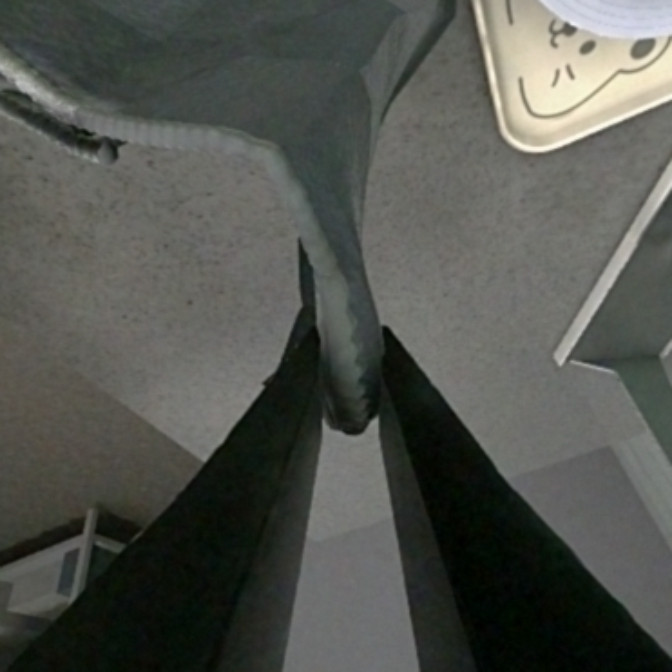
### What depth does the camera see the dark grey cloth at pixel (153,71) at?
[A] 9.5 cm
[B] 18.4 cm
[C] 4.9 cm
A

### What's the depth of the spot at (415,441) in this frame?
[A] 6.3 cm
[B] 3.8 cm
A

### Which of these two is further from the camera: the spot at (218,538), the spot at (426,95)?
[A] the spot at (218,538)
[B] the spot at (426,95)
B

### Along the viewing direction, how far away is the spot at (374,198)?
[A] 35.9 cm
[B] 12.5 cm
[C] 17.7 cm
[D] 25.2 cm
A

### What's the distance from my viewpoint to the spot at (82,62)?
[A] 5.3 cm
[B] 9.2 cm
B

